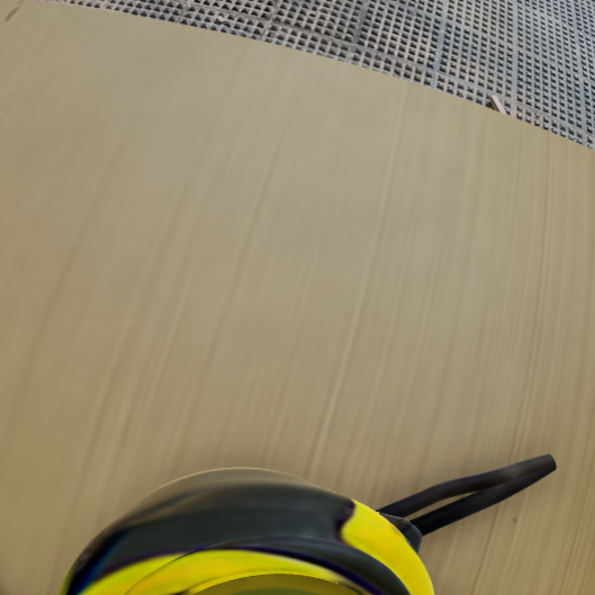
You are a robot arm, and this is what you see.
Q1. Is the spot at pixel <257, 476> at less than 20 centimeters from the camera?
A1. yep

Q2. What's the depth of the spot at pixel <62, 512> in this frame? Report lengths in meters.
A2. 0.123 meters

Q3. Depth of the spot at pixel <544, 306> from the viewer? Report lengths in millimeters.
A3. 152 millimeters

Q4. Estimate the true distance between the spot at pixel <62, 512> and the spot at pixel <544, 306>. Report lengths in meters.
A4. 0.149 meters

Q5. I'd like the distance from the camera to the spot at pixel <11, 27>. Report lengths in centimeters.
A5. 16.0 centimeters

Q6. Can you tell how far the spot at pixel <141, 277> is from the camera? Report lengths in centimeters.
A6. 14.2 centimeters

